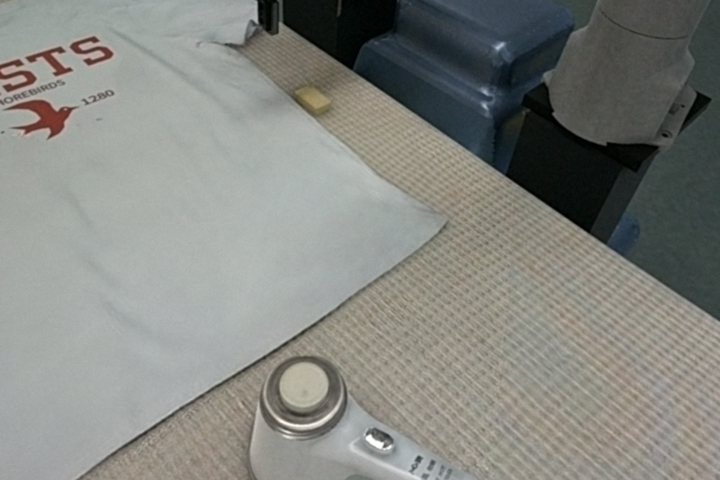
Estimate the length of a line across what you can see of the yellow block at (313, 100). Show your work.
Real size ≈ 4.4 cm
Opposite edges: (299, 89), (326, 110)
Size in pixels = √((326 - 299)² + (110 - 89)²) = 34 px
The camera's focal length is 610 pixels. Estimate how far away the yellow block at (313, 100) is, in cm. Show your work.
Depth = focal length × real size / size in pixels = 610 × 4.4 / 34 = 78.9 cm
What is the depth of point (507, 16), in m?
0.900
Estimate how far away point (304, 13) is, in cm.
102.6
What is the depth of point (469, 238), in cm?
62.3
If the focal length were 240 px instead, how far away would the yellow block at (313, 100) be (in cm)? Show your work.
Depth = focal length × real size / size in pixels = 240 × 4.4 / 34 = 31.1 cm
